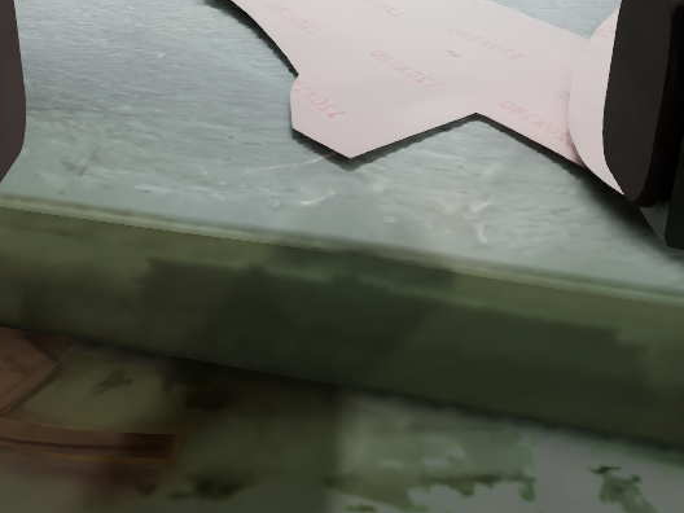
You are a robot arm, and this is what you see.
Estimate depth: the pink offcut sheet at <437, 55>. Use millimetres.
approximately 308 millimetres
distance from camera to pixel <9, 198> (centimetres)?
approximately 23.8 centimetres
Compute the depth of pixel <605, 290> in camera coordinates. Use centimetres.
approximately 21.3 centimetres
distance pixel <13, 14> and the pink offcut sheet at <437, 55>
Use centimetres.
approximately 19.3 centimetres
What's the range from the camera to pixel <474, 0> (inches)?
approximately 13.9 inches
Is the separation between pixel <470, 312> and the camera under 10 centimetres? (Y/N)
N
